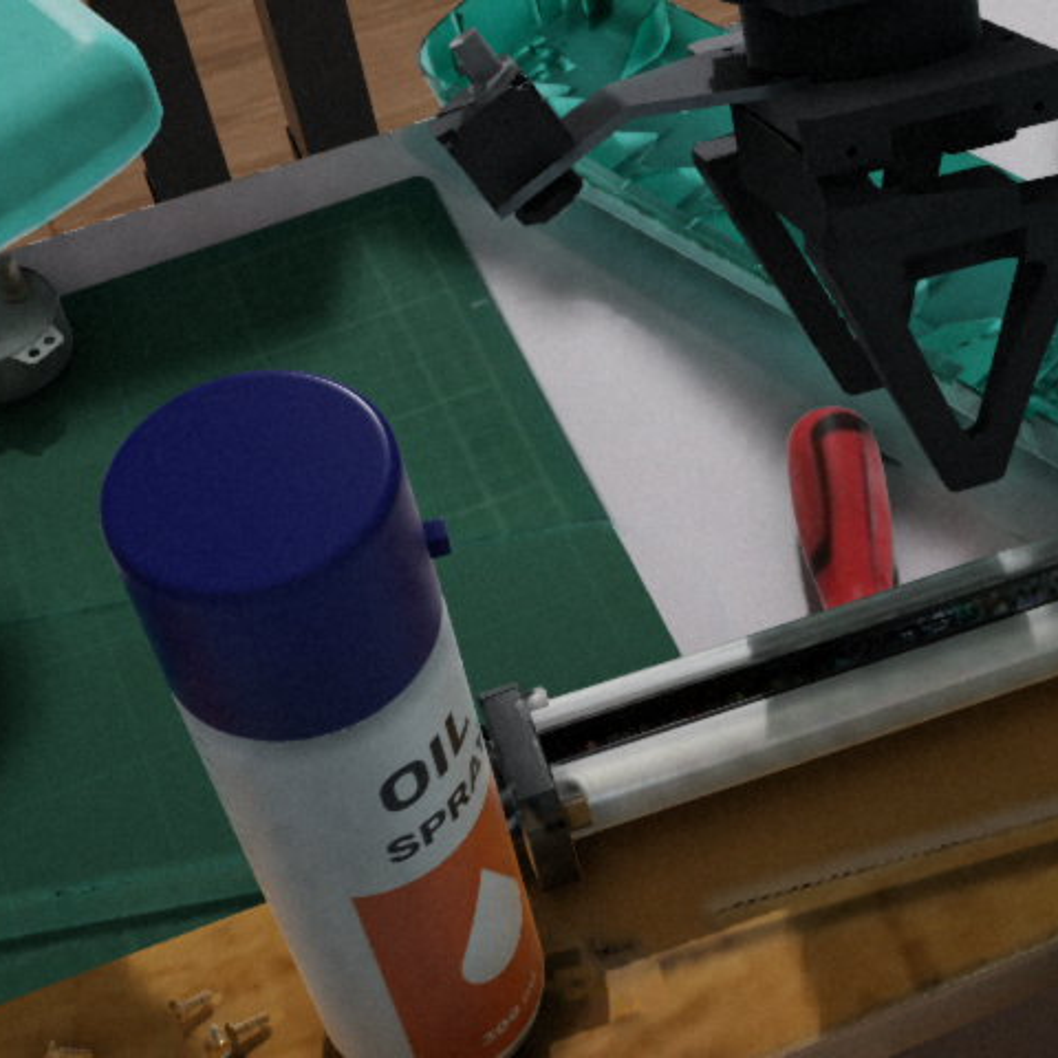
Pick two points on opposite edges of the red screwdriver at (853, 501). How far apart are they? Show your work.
Physical span ≈ 3.1 cm
Endpoints: (793, 514), (888, 495)
Span in pixels = √((888 − 793)² + (514 − 495)²) = 97 px
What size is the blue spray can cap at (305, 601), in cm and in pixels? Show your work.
Physical span ≈ 7.1 cm
Endpoints: (208, 381), (358, 722)
Span in pixels = √((358 − 208)² + (722 − 381)²) = 373 px
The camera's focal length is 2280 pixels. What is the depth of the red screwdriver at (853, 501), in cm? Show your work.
Depth = focal length × physical span ÷ span in pixels = 2280 × 3.1 ÷ 97 = 72.9 cm
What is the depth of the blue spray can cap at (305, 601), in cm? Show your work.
Depth = focal length × physical span ÷ span in pixels = 2280 × 7.1 ÷ 373 = 43.4 cm
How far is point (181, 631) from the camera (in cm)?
41.3
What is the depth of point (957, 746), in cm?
61.6
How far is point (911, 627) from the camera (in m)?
0.613
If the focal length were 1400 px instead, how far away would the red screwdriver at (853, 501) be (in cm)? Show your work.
Depth = focal length × physical span ÷ span in pixels = 1400 × 3.1 ÷ 97 = 44.7 cm
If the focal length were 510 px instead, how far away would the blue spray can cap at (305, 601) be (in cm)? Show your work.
Depth = focal length × physical span ÷ span in pixels = 510 × 7.1 ÷ 373 = 9.7 cm
